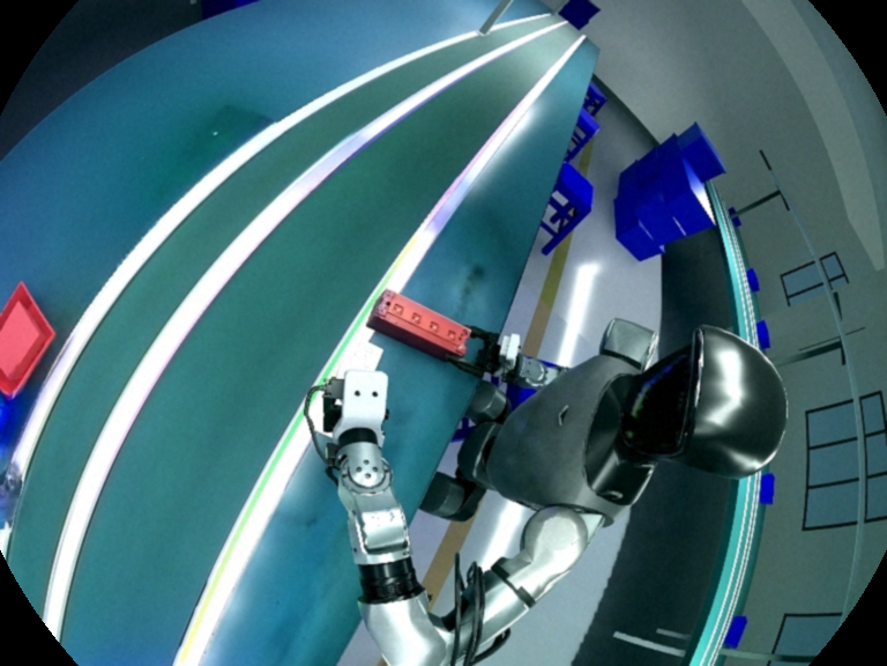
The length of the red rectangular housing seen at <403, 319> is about 18.6 cm.
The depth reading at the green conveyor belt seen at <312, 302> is 57.5 cm.
